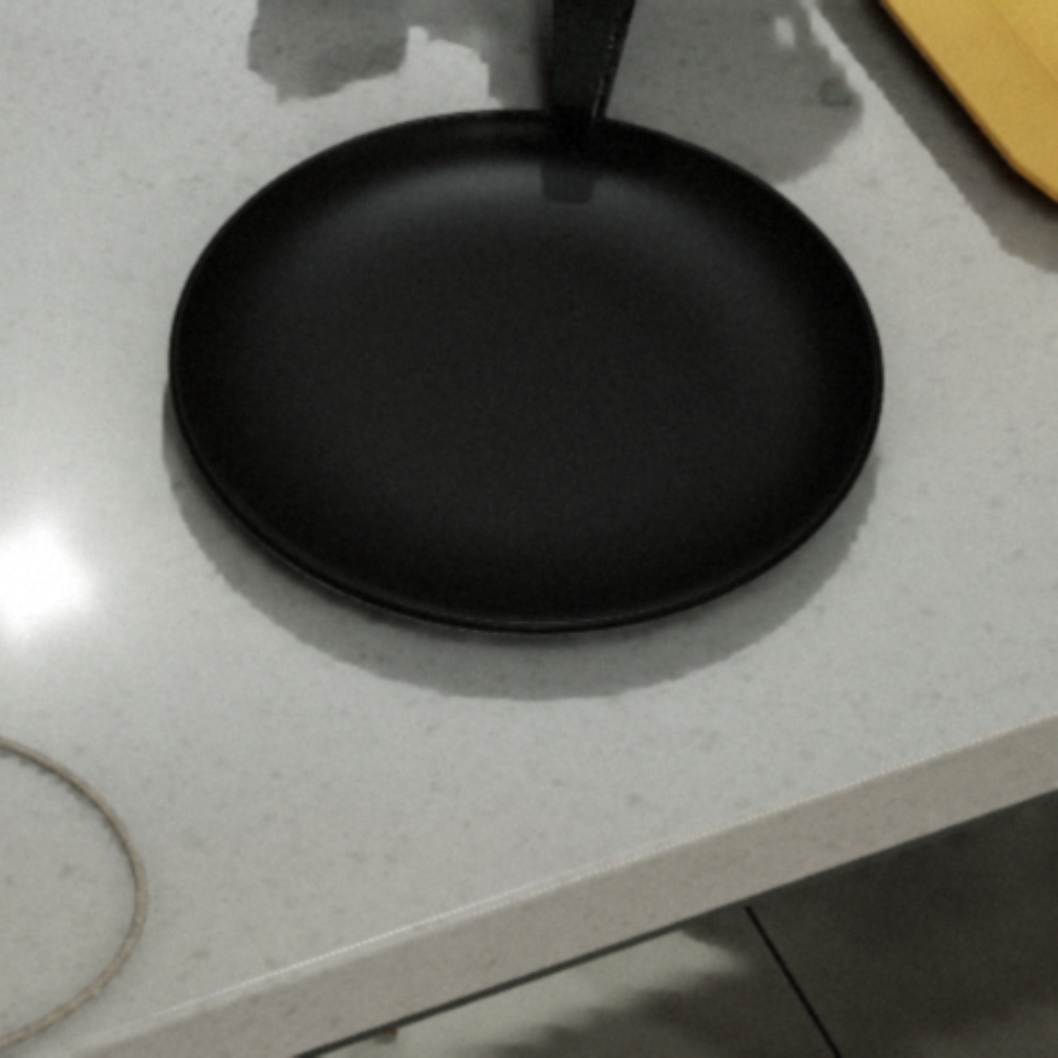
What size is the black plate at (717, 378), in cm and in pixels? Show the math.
Real size ≈ 20.3 cm
Edges: (167, 372), (883, 372)
Apparent size = 883 − 167 = 716 px
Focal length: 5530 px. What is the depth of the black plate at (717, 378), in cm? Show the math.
Depth = focal length × real size ÷ apparent size = 5530 × 20.3 ÷ 716 = 156.8 cm
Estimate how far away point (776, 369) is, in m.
1.575
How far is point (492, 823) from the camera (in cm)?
147.6
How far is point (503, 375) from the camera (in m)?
1.574
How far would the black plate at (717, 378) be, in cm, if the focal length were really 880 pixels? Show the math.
Depth = focal length × real size ÷ apparent size = 880 × 20.3 ÷ 716 = 24.9 cm
